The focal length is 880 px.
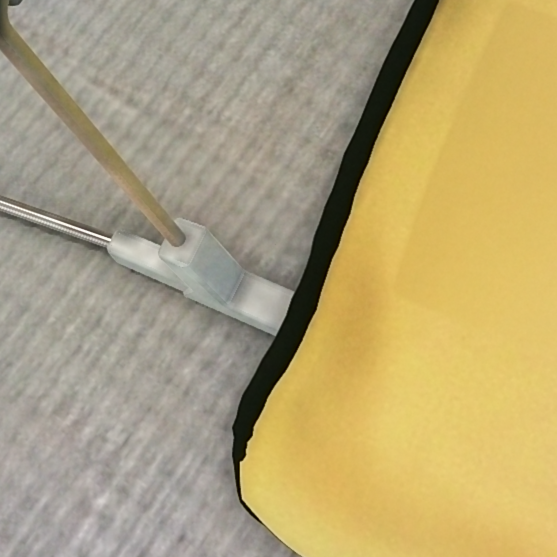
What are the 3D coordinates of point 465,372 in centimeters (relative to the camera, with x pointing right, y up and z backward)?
(5.6, -2.8, -26.7)

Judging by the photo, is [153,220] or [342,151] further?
[342,151]

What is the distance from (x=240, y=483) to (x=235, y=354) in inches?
1.65

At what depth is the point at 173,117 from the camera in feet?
1.018

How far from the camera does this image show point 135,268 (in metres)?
0.285

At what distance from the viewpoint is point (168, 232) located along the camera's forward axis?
0.239m

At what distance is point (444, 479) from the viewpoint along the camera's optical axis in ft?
0.848

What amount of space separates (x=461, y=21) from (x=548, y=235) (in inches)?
3.14

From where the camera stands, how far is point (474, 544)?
0.827 feet

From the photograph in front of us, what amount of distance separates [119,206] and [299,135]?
0.217 ft

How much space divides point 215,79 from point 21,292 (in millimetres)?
100

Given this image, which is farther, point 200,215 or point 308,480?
point 200,215

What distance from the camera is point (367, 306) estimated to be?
0.892 feet

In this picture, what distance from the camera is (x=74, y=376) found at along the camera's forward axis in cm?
28.5

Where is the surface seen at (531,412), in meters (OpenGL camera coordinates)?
(0.075, -0.040, -0.262)

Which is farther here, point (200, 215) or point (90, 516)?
point (200, 215)

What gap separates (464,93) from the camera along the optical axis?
29.4 centimetres
